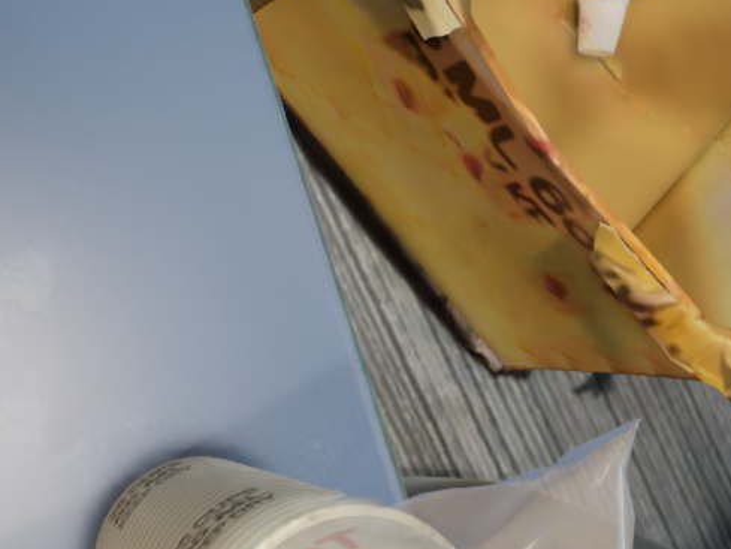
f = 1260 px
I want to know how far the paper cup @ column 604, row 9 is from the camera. about 138 cm
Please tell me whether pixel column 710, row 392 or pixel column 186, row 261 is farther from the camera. pixel column 710, row 392
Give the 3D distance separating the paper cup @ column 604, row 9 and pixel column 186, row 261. about 112 cm
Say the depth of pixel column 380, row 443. about 36 cm
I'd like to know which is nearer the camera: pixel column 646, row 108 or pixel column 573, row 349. pixel column 573, row 349
